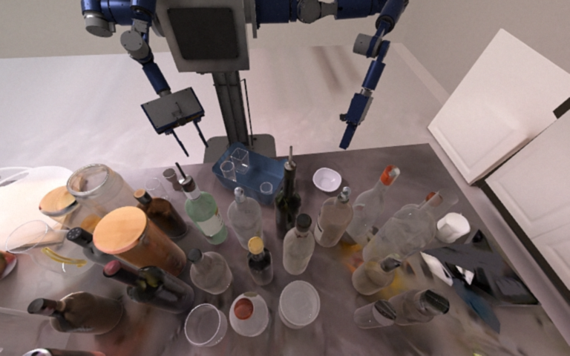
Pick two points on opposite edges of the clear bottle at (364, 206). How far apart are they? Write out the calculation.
Actual span ≈ 7.7 cm
Endpoints: (355, 200), (379, 216)
Span in pixels = √((379 − 355)² + (216 − 200)²) = 29 px
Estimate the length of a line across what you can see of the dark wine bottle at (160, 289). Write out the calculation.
Actual span ≈ 8.3 cm
Endpoints: (155, 307), (166, 271)
Span in pixels = √((166 − 155)² + (307 − 271)²) = 38 px
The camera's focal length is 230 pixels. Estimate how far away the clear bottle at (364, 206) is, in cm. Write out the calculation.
Distance = focal length × actual span ÷ span in pixels = 230 × 7.7 ÷ 29 = 61.1 cm
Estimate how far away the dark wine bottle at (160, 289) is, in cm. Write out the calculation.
Distance = focal length × actual span ÷ span in pixels = 230 × 8.3 ÷ 38 = 50.2 cm
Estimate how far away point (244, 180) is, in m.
0.869
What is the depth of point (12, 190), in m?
0.800
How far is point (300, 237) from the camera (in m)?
0.486
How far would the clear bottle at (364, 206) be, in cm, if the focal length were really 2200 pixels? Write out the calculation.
Distance = focal length × actual span ÷ span in pixels = 2200 × 7.7 ÷ 29 = 584.1 cm
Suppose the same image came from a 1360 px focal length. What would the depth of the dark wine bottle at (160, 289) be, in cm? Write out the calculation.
Distance = focal length × actual span ÷ span in pixels = 1360 × 8.3 ÷ 38 = 297.1 cm
